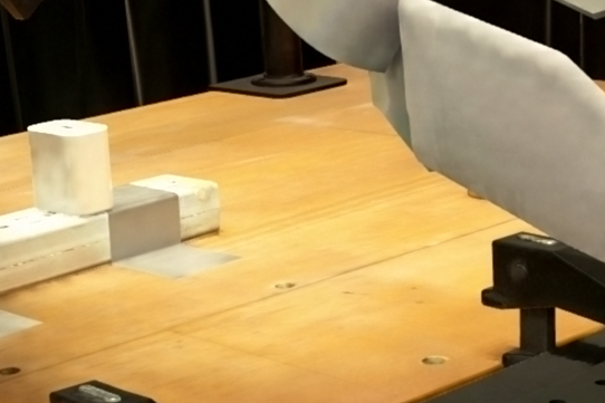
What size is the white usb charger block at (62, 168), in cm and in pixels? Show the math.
Physical size: about 4.2 cm
Edges: (31, 171), (110, 165)
Apparent size = sqrt((110 - 31)^2 + (171 - 165)^2) = 79 px
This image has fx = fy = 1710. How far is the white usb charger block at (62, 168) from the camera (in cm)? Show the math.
Distance from the camera = focal length * physical size / apparent size = 1710 * 4.2 / 79 = 90.9 cm
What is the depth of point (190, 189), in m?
0.896
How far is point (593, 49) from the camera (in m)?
1.266
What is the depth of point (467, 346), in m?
0.699
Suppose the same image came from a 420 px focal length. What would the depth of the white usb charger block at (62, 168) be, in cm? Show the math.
Distance from the camera = focal length * physical size / apparent size = 420 * 4.2 / 79 = 22.3 cm
